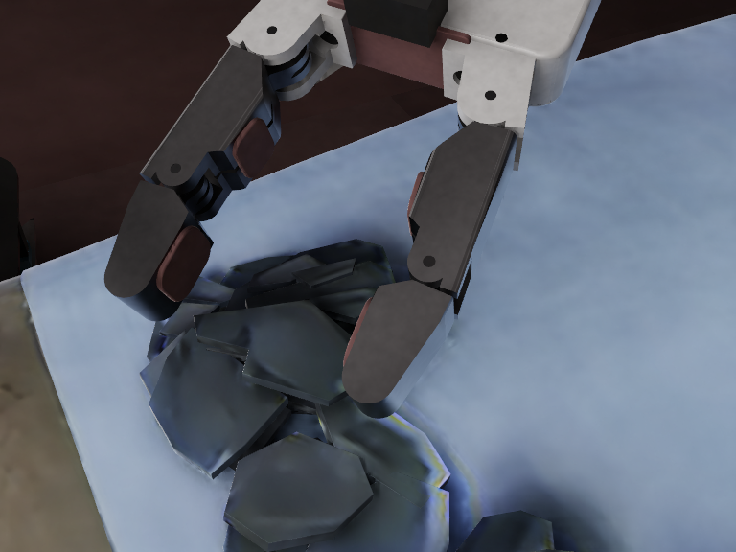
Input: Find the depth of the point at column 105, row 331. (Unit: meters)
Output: 0.372 metres.
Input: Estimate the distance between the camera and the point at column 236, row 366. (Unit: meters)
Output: 0.325 metres.
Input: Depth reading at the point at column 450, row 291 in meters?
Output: 0.273 metres.
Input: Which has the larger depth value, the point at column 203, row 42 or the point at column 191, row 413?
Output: The point at column 203, row 42.
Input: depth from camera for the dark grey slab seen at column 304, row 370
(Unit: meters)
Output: 0.316 metres.
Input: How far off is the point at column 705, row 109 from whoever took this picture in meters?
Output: 0.510 metres.
